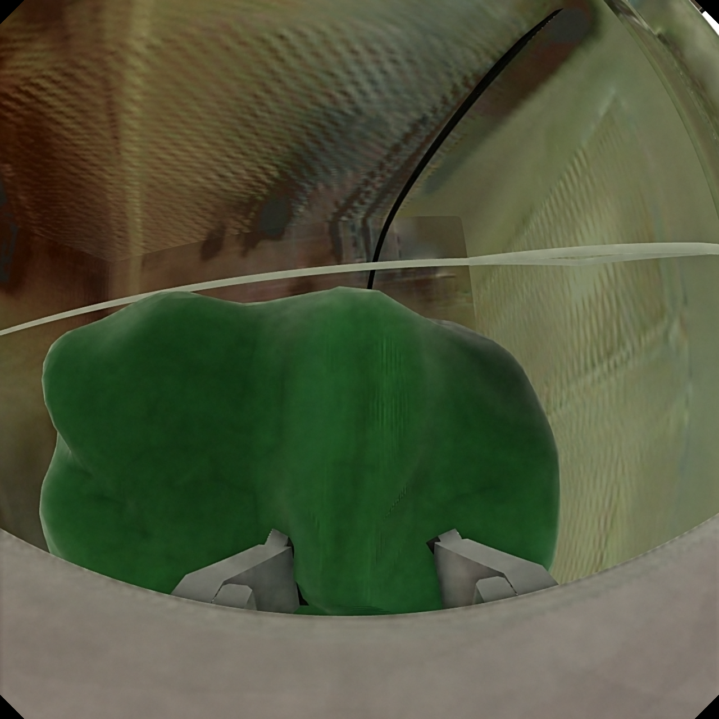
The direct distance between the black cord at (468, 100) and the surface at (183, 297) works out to 25.2 cm.
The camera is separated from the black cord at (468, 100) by 20.1 cm.
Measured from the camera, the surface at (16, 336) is 26.3 cm away.
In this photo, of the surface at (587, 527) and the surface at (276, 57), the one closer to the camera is the surface at (276, 57).
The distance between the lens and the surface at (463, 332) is 10.7 cm.
